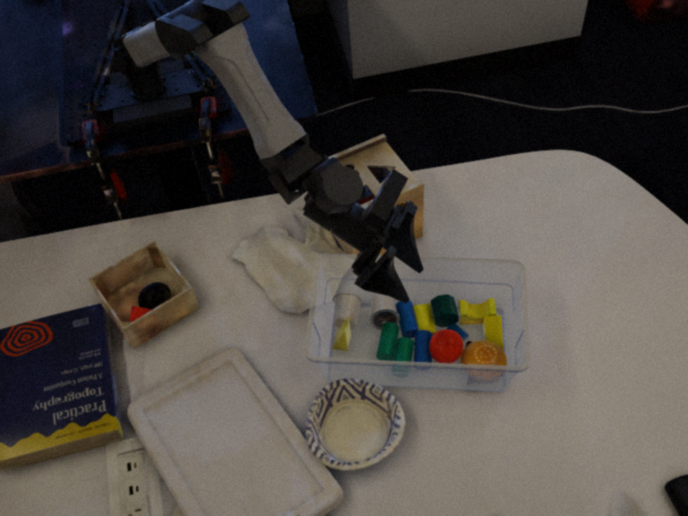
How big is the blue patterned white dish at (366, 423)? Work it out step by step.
Real span ≈ 14.8 cm
Edge pixels: (309, 411), (400, 441)
Span in the image = √((400 - 309)² + (441 - 411)²) = 96 px
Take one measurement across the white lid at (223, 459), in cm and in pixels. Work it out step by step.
Real span ≈ 20.6 cm
Edge pixels: (170, 491), (291, 420)
Span in the image = √((291 - 170)² + (491 - 420)²) = 140 px
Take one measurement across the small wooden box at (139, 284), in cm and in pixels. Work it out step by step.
Real span ≈ 14.7 cm
Edge pixels: (123, 258), (167, 328)
Span in the image = √((167 - 123)² + (328 - 258)²) = 83 px
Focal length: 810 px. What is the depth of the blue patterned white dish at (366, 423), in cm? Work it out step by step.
Distance from the camera = focal length × real span / span in the image = 810 × 14.8 / 96 = 124.9 cm
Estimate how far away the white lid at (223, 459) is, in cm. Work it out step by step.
Distance from the camera = focal length × real span / span in the image = 810 × 20.6 / 140 = 119.2 cm
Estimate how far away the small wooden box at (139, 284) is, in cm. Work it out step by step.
Distance from the camera = focal length × real span / span in the image = 810 × 14.7 / 83 = 143.5 cm
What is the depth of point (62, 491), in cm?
123.0
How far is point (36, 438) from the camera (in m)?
1.237
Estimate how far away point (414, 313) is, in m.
1.357
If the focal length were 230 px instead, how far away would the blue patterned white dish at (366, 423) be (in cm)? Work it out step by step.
Distance from the camera = focal length × real span / span in the image = 230 × 14.8 / 96 = 35.5 cm
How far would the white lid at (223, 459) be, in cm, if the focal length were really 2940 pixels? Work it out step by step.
Distance from the camera = focal length × real span / span in the image = 2940 × 20.6 / 140 = 432.6 cm
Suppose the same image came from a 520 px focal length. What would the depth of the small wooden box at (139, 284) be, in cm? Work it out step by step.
Distance from the camera = focal length × real span / span in the image = 520 × 14.7 / 83 = 92.1 cm
